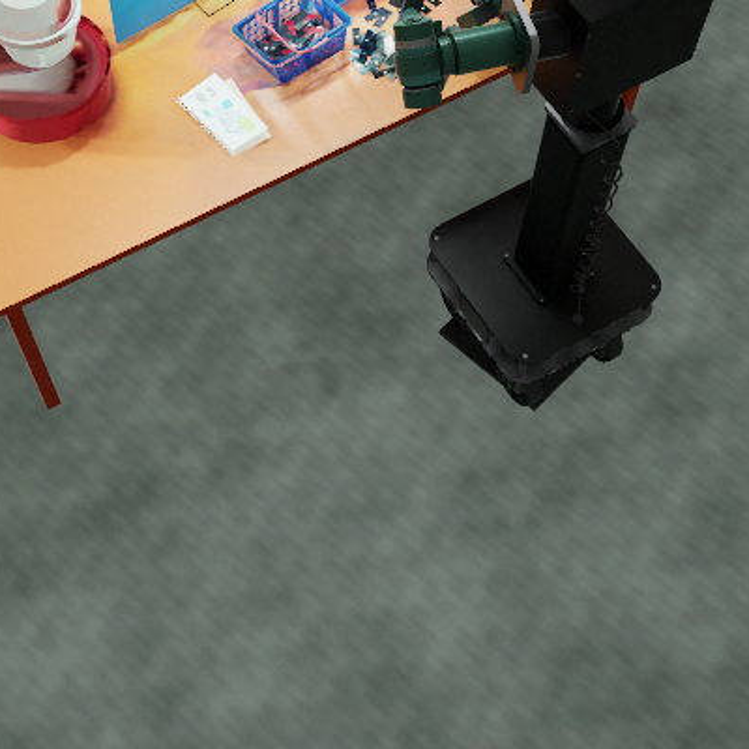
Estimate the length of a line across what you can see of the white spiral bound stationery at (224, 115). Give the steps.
Physical span ≈ 12.1 cm
Edge pixels: (205, 130), (246, 101)
Span in pixels = √((246 − 205)² + (130 − 101)²) = 50 px
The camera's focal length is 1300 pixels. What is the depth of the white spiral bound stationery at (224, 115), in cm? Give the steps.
Distance from the camera = focal length × physical span ÷ span in pixels = 1300 × 12.1 ÷ 50 = 314.6 cm
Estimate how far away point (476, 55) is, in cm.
242.0
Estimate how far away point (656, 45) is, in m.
2.561
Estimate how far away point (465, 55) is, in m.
2.415
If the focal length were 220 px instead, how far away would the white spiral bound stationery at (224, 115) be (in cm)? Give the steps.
Distance from the camera = focal length × physical span ÷ span in pixels = 220 × 12.1 ÷ 50 = 53.2 cm
